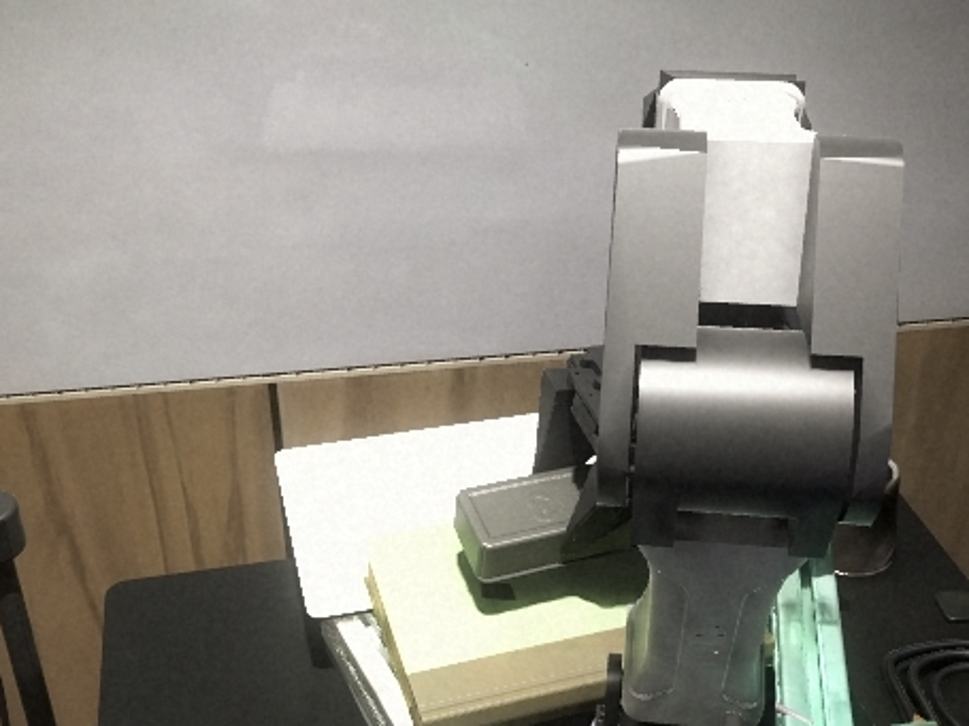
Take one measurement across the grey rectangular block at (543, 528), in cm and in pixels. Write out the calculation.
Physical size ≈ 5.7 cm
Edge pixels: (531, 475), (553, 568)
Apparent size = √((553 - 531)² + (568 - 475)²) = 96 px
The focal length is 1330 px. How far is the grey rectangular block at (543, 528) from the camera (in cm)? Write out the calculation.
Distance from the camera = focal length · physical size / apparent size = 1330 · 5.7 / 96 = 79.0 cm
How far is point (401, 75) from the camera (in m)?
1.15
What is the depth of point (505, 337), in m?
1.31
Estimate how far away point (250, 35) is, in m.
1.11
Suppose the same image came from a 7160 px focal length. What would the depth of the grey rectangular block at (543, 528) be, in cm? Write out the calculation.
Distance from the camera = focal length · physical size / apparent size = 7160 · 5.7 / 96 = 425.1 cm
